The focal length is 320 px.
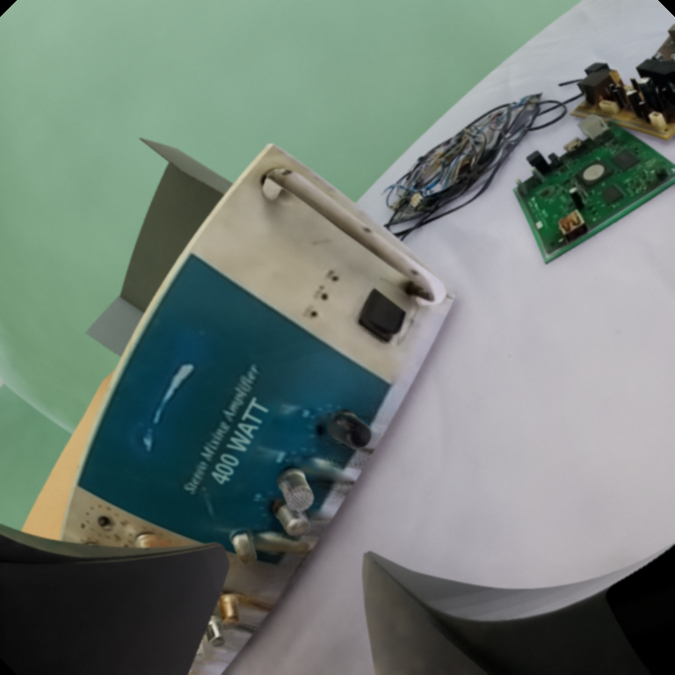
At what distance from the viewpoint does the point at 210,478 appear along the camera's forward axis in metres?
0.140

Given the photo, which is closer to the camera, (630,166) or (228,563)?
(228,563)

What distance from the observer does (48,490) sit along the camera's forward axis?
1.139ft

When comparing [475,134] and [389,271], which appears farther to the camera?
[475,134]

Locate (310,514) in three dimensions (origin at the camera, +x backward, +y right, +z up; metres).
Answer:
(-0.162, -0.015, -0.100)

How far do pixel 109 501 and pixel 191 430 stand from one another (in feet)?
0.208

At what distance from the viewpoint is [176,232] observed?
53.0cm

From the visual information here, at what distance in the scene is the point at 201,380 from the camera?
0.447 ft

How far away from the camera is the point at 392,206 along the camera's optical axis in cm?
38.2

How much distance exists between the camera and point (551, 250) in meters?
0.141

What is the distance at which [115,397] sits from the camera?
0.120 meters

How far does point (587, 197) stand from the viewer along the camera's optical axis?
0.130 metres

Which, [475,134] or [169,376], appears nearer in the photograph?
[169,376]

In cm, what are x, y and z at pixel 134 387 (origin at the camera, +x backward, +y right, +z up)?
(-12.4, -9.2, -2.2)

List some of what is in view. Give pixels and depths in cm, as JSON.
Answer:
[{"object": "green circuit board", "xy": [591, 177], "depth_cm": 13.1}]

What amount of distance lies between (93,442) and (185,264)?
0.315ft

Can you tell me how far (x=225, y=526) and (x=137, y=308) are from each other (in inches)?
26.49

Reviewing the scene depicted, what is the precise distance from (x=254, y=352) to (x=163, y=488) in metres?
0.083
